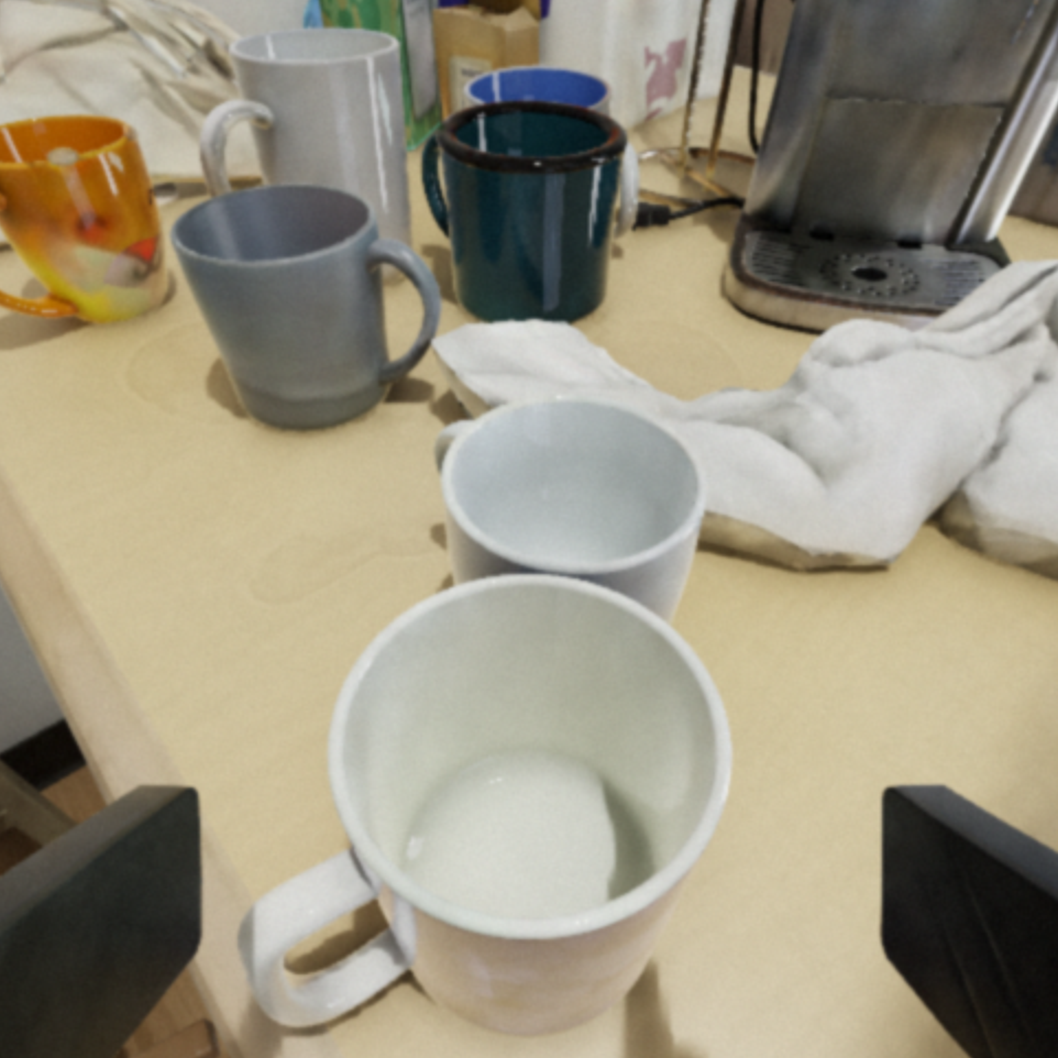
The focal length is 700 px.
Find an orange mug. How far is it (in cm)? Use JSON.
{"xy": [104, 247], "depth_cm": 38.4}
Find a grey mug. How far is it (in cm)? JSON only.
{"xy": [300, 364], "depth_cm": 31.9}
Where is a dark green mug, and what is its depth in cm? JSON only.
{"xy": [550, 265], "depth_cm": 38.9}
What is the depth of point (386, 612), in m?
0.273
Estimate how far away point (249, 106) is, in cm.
36.3
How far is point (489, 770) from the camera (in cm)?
22.0
